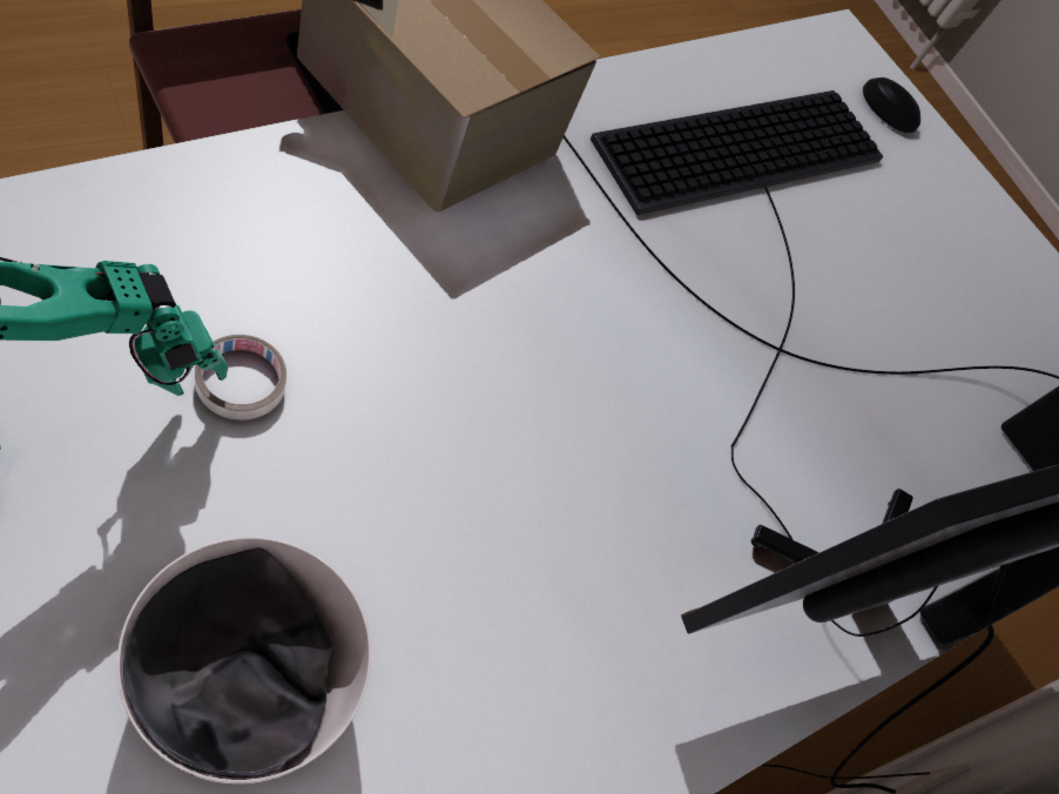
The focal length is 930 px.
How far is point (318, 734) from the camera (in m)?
0.793
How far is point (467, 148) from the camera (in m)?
1.042
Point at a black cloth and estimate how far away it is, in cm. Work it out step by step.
Position in the image: (244, 661)
Opposite edges: (173, 577), (285, 764)
Size in the image = √((285 − 173)² + (764 − 577)²) = 218 px
Actual size ≈ 18.2 cm
Distance = focal length × actual size / size in the image = 930 × 18.2 / 218 = 77.6 cm
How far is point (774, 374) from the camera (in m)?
1.119
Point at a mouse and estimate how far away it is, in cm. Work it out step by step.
Position in the image: (892, 94)
Opposite edges: (869, 80), (917, 129)
Size in the image = √((917 − 869)² + (129 − 80)²) = 69 px
Actual size ≈ 10.5 cm
Distance = focal length × actual size / size in the image = 930 × 10.5 / 69 = 141.5 cm
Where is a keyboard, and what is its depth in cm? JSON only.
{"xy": [766, 141], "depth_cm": 128.2}
